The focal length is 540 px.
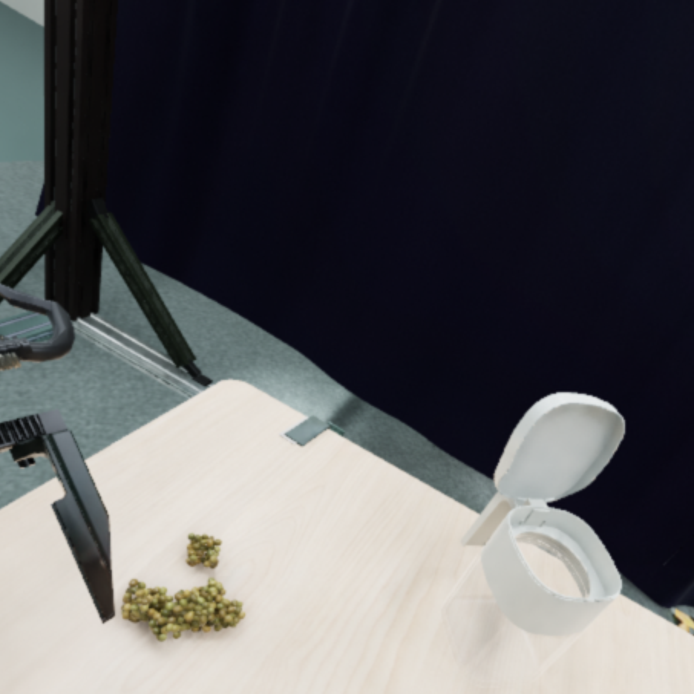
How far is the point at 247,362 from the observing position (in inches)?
66.11

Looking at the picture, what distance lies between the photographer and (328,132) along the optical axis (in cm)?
163.3

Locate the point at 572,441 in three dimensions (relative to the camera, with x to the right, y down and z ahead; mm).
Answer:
(149, 63, 325)

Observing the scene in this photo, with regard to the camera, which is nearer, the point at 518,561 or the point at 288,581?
the point at 518,561

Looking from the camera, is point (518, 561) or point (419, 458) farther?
point (419, 458)

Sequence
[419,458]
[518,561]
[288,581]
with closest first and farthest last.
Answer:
1. [518,561]
2. [288,581]
3. [419,458]

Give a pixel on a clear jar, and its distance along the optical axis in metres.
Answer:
[492,616], 0.291 metres

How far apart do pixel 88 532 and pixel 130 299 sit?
161.7 centimetres

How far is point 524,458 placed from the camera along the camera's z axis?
1.067ft

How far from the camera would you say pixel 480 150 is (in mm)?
1436

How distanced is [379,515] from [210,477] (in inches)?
5.07

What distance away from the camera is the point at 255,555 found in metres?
0.36

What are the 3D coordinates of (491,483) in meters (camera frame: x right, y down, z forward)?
(0.447, 0.424, 1.539)

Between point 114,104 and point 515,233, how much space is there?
1176mm

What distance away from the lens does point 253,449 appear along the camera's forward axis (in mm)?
450

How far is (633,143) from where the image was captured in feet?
4.13

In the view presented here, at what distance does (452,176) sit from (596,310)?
0.50 m

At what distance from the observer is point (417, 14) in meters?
1.51
